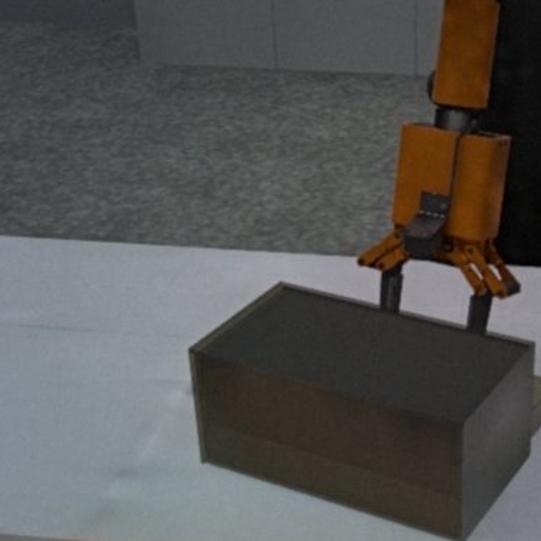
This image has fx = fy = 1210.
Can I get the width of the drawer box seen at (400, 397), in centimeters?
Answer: 16
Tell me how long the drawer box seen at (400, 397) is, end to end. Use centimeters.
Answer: 27
